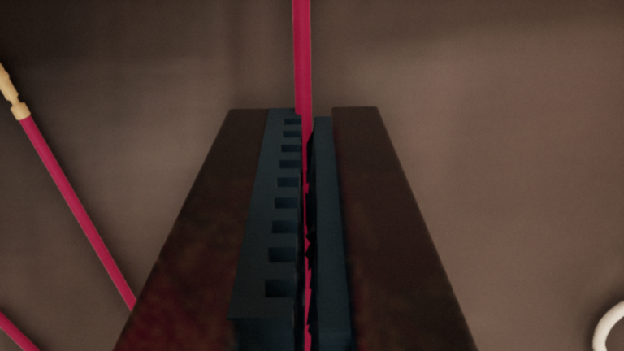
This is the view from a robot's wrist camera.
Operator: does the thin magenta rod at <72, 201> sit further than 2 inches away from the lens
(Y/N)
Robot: Y
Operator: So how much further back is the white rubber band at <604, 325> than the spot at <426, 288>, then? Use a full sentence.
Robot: The additional distance from the camera to the white rubber band at <604, 325>, beyond the spot at <426, 288>, is 3.7 inches.
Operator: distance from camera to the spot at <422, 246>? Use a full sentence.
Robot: From where the picture was taken, the spot at <422, 246> is about 1.7 inches away.
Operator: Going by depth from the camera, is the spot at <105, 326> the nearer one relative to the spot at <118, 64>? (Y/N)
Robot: N
